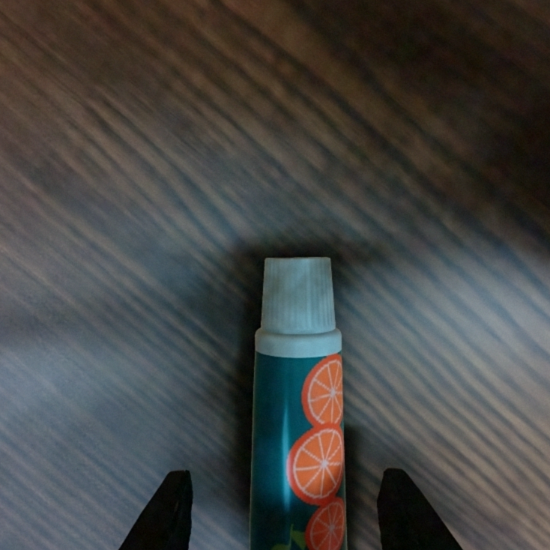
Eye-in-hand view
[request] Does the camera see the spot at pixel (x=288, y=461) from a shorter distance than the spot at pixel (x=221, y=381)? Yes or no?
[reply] Yes
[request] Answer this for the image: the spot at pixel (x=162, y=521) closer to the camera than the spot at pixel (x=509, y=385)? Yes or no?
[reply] Yes
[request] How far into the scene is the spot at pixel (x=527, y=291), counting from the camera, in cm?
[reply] 12.3
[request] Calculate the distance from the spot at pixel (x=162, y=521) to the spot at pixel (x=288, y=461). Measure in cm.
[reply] 3.1
